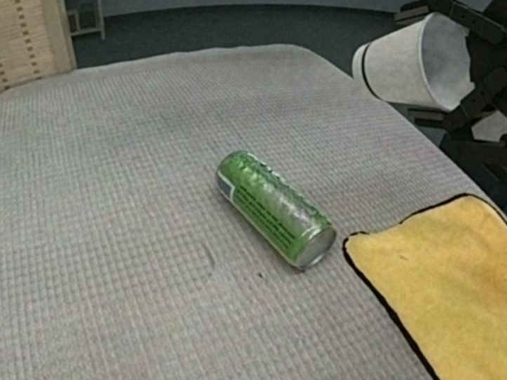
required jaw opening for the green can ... 5 cm.
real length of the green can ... 15 cm.
